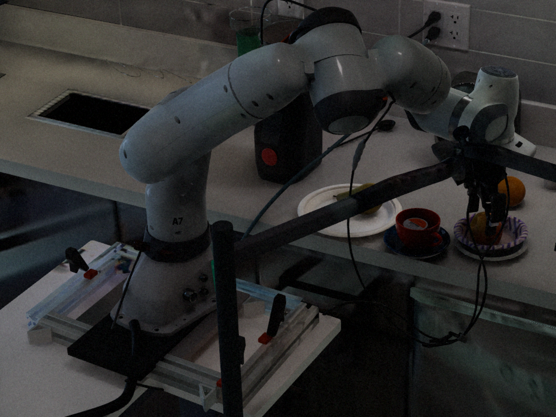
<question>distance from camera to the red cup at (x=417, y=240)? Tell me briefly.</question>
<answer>Approximately 262 cm.</answer>
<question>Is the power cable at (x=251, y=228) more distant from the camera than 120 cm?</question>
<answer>Yes</answer>
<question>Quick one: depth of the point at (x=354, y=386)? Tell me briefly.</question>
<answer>It's roughly 289 cm from the lens.</answer>
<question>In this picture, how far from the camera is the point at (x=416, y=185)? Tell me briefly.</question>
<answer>Close to 214 cm.</answer>
